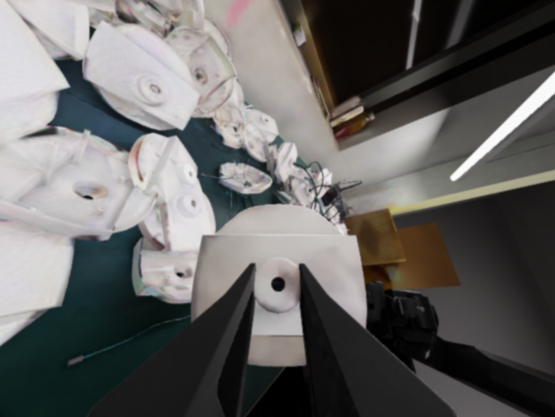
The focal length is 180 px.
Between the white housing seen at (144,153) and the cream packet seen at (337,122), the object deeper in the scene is the cream packet.
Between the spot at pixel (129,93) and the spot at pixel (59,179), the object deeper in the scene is the spot at pixel (129,93).
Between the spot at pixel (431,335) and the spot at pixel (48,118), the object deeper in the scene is the spot at pixel (431,335).
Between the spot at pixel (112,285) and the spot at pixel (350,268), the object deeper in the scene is the spot at pixel (112,285).
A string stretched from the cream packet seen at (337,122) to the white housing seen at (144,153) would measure 80.6 centimeters.
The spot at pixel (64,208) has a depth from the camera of 15.1 centimeters.
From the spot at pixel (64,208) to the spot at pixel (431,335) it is 68.0 centimeters.
